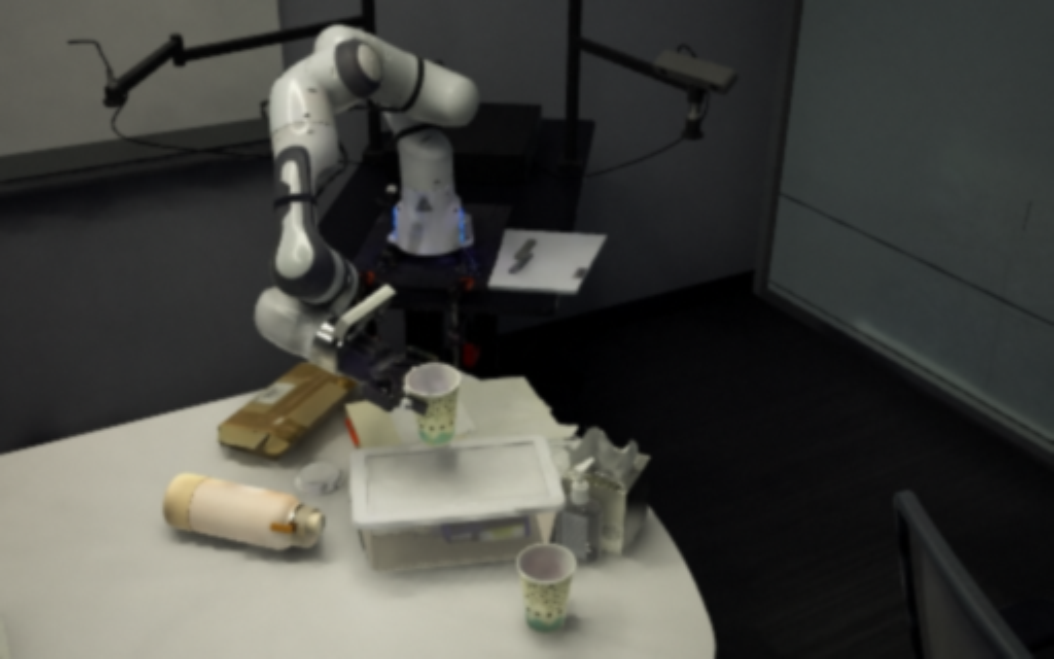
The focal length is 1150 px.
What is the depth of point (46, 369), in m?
3.116
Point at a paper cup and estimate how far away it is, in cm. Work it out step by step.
Pixel: (429, 388)
Edge pixels: (433, 362), (433, 446)
Size in pixels = 446 − 362 = 84 px
Actual size ≈ 13.5 cm
Depth = focal length × actual size / size in pixels = 1150 × 13.5 / 84 = 184.8 cm
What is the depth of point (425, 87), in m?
2.245
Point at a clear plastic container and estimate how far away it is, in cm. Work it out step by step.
Pixel: (414, 540)
Edge pixels: (366, 551), (551, 534)
Size in pixels = √((551 − 366)² + (551 − 534)²) = 186 px
Actual size ≈ 29.5 cm
Depth = focal length × actual size / size in pixels = 1150 × 29.5 / 186 = 182.4 cm
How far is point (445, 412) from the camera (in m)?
1.812
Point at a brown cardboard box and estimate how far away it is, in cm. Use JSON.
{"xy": [289, 402], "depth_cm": 217.3}
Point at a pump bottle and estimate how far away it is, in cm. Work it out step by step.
Pixel: (571, 532)
Edge pixels: (558, 527), (600, 529)
Size in pixels = √((600 − 558)² + (529 − 527)²) = 42 px
Actual size ≈ 7.0 cm
Depth = focal length × actual size / size in pixels = 1150 × 7.0 / 42 = 191.7 cm
